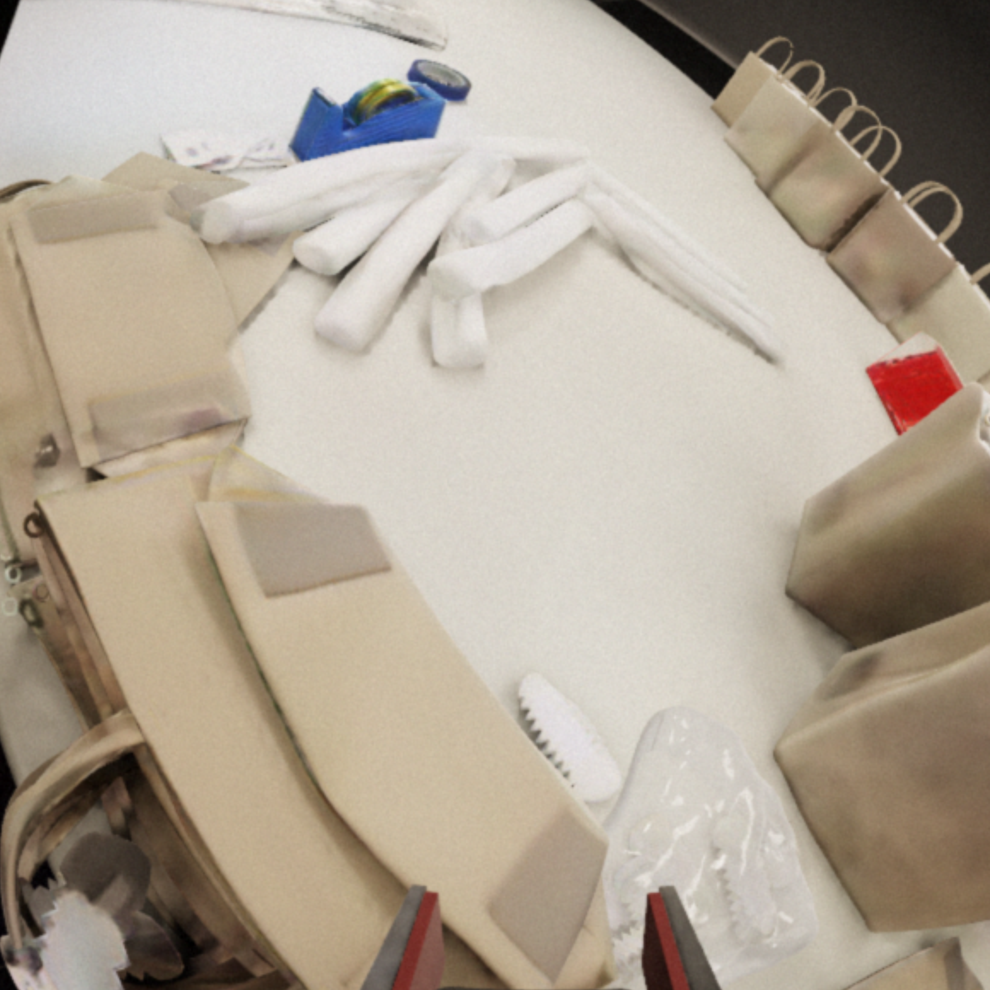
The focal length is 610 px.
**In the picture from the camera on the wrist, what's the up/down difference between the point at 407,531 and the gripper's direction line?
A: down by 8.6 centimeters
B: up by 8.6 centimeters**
B: up by 8.6 centimeters

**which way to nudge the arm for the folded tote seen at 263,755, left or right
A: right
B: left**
B: left

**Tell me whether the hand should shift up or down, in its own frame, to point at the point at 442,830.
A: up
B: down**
B: down

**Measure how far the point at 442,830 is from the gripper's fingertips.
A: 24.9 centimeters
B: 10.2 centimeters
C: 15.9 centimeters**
C: 15.9 centimeters

